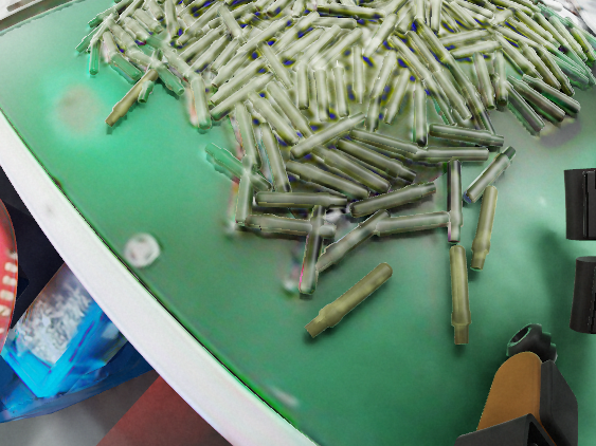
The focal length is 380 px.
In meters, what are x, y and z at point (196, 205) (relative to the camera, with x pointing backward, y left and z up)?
(-0.137, 0.038, 0.007)

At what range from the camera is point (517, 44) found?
151 mm

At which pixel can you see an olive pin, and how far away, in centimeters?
(462,331), 10.9 centimeters

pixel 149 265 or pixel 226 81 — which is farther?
pixel 226 81

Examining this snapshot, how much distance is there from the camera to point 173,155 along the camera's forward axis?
146 mm

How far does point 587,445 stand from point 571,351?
39 millimetres

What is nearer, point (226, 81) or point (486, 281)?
point (486, 281)

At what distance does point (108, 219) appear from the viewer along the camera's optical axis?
138 millimetres

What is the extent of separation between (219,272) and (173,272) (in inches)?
0.69

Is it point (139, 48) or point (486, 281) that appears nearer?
point (486, 281)

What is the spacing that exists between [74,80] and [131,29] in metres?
0.043

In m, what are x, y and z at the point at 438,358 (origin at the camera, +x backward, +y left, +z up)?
(-0.113, -0.047, -0.044)

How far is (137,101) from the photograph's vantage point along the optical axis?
0.518ft

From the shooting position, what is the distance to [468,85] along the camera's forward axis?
0.141m

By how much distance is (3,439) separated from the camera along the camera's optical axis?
71.7 centimetres

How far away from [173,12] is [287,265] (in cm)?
14.8

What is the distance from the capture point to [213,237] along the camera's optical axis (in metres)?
0.133

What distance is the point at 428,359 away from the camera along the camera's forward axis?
0.371ft
